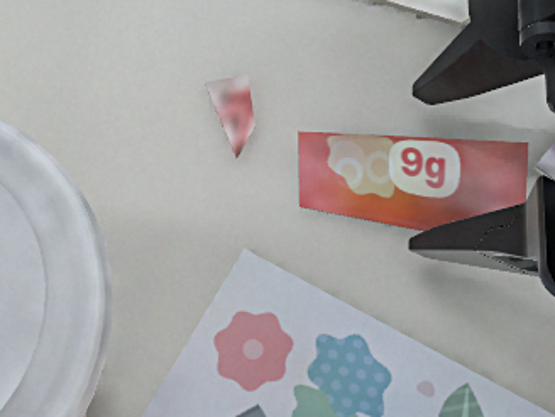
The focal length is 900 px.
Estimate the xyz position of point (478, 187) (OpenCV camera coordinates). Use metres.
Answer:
(0.069, -0.007, 0.314)

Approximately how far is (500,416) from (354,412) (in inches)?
1.81

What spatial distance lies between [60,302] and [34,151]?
0.099 feet

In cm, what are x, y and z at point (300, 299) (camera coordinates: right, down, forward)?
(0.7, 2.9, 29.3)

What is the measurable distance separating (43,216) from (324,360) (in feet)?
0.455

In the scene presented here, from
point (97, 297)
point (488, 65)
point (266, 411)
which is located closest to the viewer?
point (97, 297)

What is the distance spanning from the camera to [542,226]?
0.732ft

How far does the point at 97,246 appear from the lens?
0.167 meters

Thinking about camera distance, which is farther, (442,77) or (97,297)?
(442,77)

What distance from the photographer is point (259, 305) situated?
0.291m

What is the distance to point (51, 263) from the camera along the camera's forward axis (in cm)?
16.7

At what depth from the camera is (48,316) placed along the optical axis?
6.39 inches

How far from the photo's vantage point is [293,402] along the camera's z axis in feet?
0.920

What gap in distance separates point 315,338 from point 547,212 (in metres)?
0.093

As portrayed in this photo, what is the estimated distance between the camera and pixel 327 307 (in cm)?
29.3

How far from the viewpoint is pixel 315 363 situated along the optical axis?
0.938 ft
